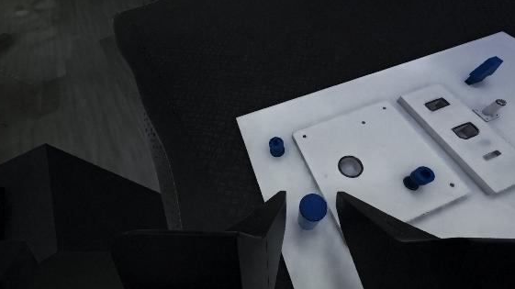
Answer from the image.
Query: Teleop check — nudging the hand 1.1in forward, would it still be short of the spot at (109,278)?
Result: yes
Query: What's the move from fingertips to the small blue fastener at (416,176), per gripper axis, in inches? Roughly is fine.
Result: 3in right, 0in up, 1in forward
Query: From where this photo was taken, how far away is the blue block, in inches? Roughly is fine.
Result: approximately 7in
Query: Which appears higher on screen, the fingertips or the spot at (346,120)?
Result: the spot at (346,120)
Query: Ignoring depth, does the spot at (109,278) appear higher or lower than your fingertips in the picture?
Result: lower
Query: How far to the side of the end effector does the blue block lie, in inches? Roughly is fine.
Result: 7in right
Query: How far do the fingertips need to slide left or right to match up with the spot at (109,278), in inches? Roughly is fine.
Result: 10in left
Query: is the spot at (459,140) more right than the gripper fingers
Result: yes
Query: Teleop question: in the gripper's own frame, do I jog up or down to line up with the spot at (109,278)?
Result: down
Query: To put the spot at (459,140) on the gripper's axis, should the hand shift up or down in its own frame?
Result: up
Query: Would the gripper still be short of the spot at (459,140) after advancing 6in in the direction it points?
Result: no
